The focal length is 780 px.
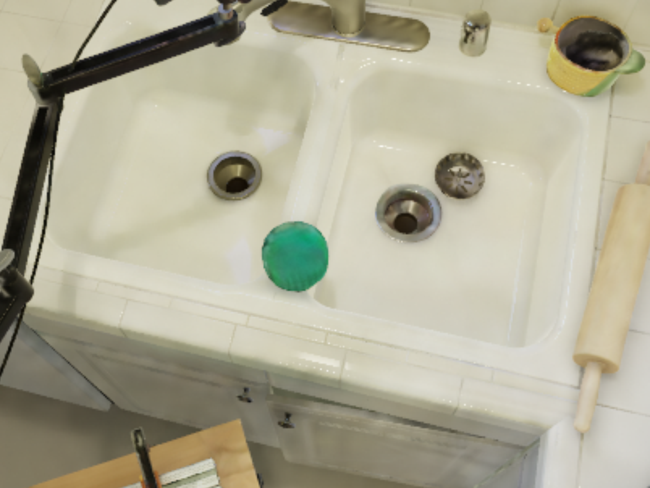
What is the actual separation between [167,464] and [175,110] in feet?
2.175

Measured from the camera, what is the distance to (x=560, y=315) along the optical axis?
3.569 ft

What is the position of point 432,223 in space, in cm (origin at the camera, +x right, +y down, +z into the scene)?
(18.4, -3.4, 136.5)

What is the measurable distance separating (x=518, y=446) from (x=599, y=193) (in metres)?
0.405

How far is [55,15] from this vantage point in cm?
130.6

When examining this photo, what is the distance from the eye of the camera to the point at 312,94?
1319 mm

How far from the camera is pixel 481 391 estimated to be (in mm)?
1040

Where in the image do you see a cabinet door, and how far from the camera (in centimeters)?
[421, 450], 137.4 centimeters

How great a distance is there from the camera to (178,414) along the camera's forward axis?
1714 mm

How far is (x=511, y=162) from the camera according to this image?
1.394 m

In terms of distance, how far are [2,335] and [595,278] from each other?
0.747 metres

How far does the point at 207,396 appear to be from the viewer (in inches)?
57.16

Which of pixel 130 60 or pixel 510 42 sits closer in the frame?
pixel 130 60

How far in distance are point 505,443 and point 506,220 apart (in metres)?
0.374

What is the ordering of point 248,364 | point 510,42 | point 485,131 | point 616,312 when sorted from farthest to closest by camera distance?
point 485,131, point 510,42, point 248,364, point 616,312

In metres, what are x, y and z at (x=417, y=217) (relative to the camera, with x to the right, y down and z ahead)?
(0.165, -0.047, 1.415)

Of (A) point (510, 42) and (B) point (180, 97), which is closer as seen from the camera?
(A) point (510, 42)

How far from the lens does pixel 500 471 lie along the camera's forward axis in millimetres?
1401

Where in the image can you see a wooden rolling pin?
(637, 231)
